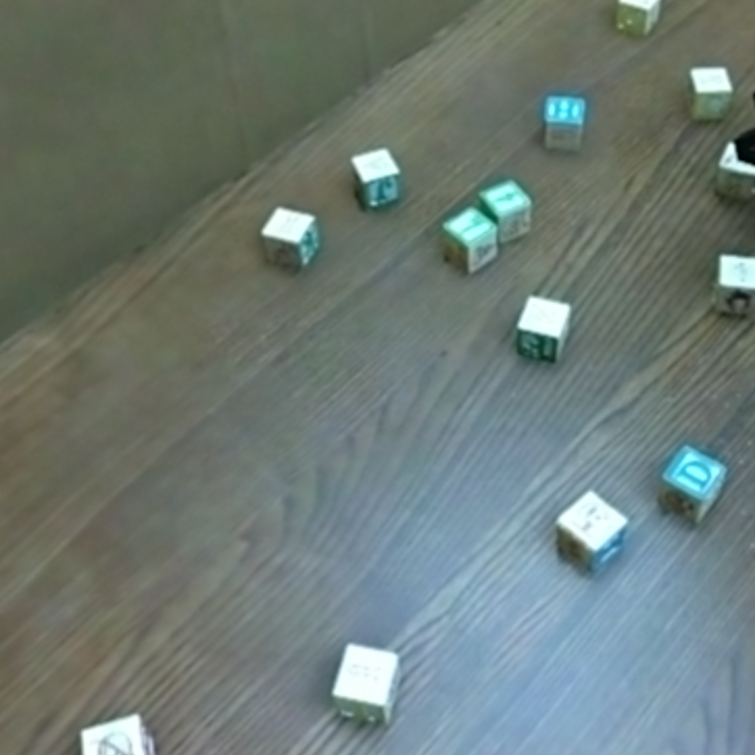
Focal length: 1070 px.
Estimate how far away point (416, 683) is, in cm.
61.8
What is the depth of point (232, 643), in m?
0.634
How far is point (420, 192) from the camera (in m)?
0.874
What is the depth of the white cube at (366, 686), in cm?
58.8
